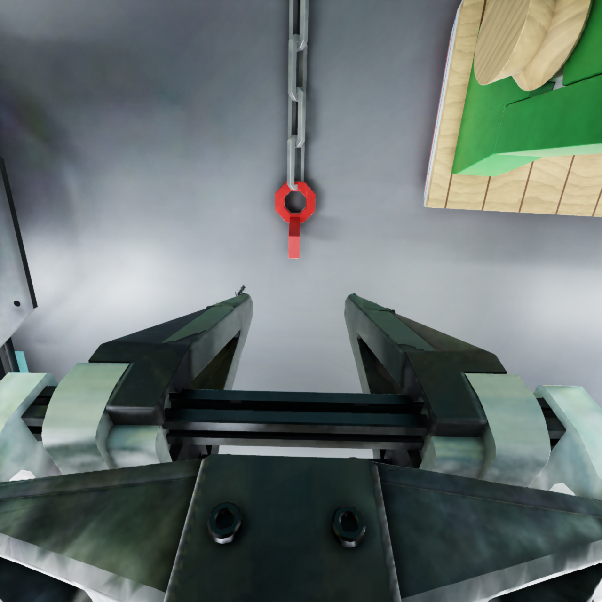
The spot at pixel 408,11 and the spot at pixel 270,60, which one is more close to the robot fingers? Reply in plain English.
=> That's the spot at pixel 270,60.
Ignoring left-right and up-down, how far ahead of the fingers along the approach axis is the chain located at 297,44 (centimetres)? Reply in plain English.
=> Around 10.1 cm to go.
What lateral offset separates the chain located at 297,44 from the gripper's fingertips (centimetres)? Reply in plain English.
=> Probably 0.2 cm to the left.
